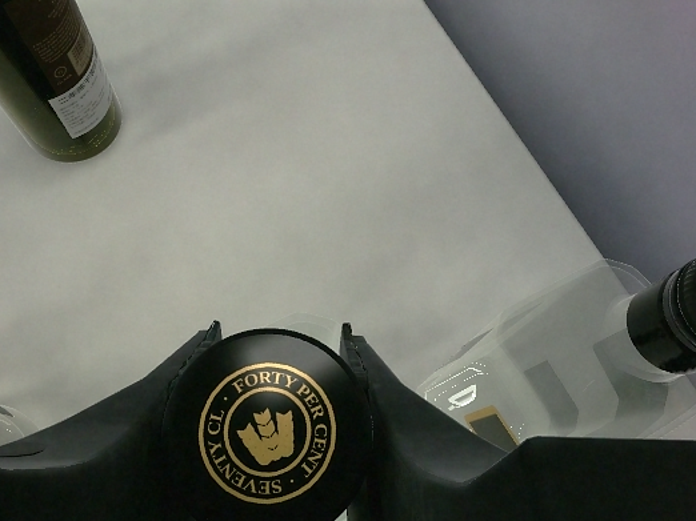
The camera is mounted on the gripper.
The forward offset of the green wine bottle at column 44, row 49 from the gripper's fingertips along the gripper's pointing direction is 24.0 centimeters.
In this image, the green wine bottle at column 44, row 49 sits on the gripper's left.
